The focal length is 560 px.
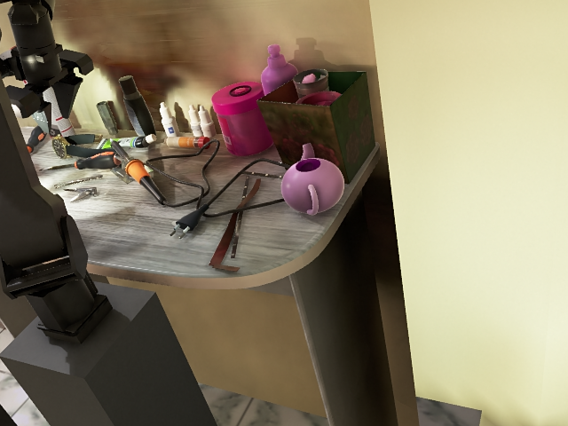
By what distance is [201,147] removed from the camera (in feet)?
3.357

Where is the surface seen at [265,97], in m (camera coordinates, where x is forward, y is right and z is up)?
(0.846, -0.027, 0.175)

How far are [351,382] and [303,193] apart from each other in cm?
44.4

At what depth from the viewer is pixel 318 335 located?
85.9cm

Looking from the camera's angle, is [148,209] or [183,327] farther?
[183,327]

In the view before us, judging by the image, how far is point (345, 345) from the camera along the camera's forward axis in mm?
976

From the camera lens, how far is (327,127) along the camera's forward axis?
2.588 ft

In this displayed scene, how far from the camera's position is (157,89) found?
1091mm

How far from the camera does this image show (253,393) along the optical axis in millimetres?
1644

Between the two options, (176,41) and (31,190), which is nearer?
(31,190)

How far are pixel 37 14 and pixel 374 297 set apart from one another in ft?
2.527

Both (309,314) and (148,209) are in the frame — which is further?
(148,209)

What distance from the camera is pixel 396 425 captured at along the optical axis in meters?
1.367

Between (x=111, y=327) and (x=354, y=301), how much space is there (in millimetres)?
461

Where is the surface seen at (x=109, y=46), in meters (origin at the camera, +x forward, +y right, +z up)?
(1.079, -0.333, 0.318)

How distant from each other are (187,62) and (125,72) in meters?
0.157

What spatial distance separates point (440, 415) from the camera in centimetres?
147.7
